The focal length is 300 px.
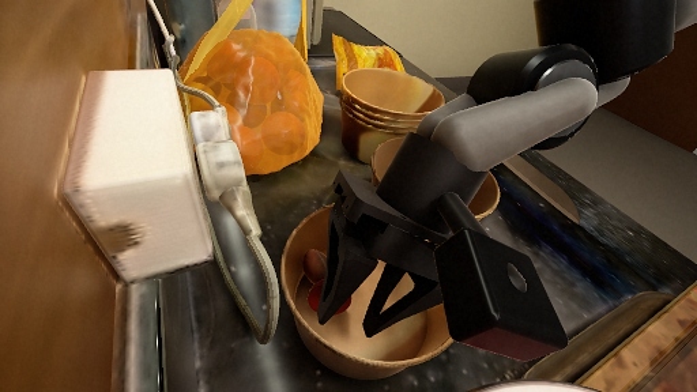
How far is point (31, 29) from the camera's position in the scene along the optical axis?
0.128m

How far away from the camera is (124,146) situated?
136mm

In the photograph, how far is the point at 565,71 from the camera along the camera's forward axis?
161mm

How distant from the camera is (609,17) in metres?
0.160

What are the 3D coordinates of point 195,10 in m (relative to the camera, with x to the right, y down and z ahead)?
(-0.219, -0.266, 0.433)

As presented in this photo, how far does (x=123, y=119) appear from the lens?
0.150 m

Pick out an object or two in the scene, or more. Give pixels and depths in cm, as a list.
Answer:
- paper bowl (364, 93): 47.2 cm
- white socket block (139, 222): 13.7 cm
- white plug (232, 180): 17.0 cm
- power cord (264, 266): 15.5 cm

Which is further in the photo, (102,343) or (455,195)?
(455,195)

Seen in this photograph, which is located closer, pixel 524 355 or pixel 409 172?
pixel 524 355

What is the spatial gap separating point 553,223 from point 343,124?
12.07 inches

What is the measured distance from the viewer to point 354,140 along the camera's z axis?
0.414 meters

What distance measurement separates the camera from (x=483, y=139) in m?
0.162

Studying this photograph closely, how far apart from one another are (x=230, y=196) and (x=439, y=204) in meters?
0.117

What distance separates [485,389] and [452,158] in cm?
11.1

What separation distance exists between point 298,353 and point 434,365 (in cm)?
10.9

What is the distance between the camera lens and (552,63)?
162 mm

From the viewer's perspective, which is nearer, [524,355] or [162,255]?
[524,355]

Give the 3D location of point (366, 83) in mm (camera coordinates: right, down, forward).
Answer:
(28, -172, 465)
